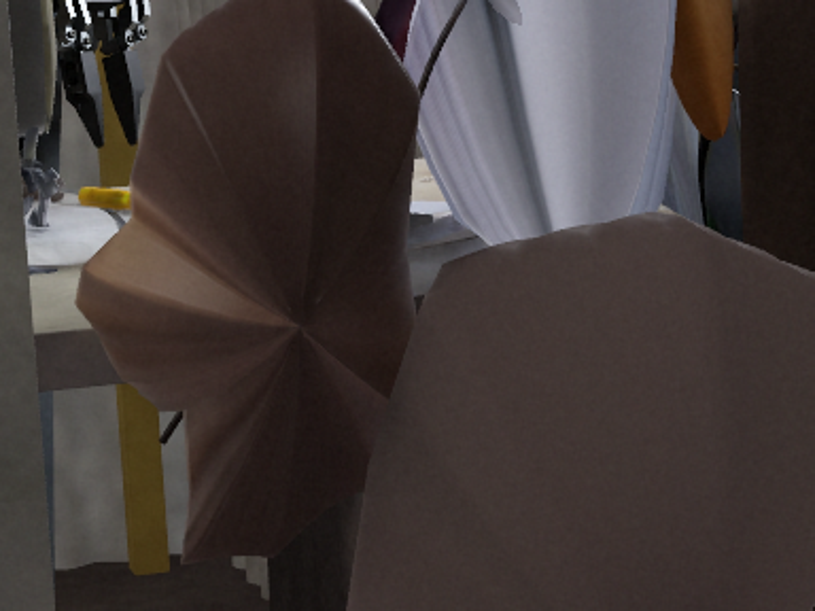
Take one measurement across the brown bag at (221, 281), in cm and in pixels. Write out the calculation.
True size ~ 16.7 cm
Edge pixels: (78, 278), (411, 285)
Size in the image = sqrt((411 - 78)**2 + (285 - 278)**2) = 333 px
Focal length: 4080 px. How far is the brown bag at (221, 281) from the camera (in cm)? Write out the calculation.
Distance = focal length * true size / size in the image = 4080 * 16.7 / 333 = 204.6 cm
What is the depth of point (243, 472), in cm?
203.3
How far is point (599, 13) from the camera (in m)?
2.24
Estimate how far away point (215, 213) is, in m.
1.98
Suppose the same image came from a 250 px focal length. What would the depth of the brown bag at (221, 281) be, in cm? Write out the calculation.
Distance = focal length * true size / size in the image = 250 * 16.7 / 333 = 12.5 cm
